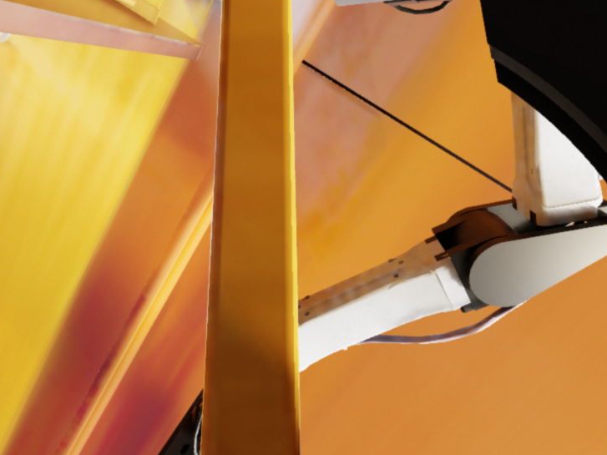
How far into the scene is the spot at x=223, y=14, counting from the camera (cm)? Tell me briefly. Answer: 9.3 cm or so.
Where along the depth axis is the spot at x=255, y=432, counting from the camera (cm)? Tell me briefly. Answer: About 6.8 cm from the camera.
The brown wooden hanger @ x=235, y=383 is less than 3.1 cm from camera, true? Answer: nope
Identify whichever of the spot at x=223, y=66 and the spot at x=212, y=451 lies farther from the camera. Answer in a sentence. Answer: The more distant is the spot at x=223, y=66.
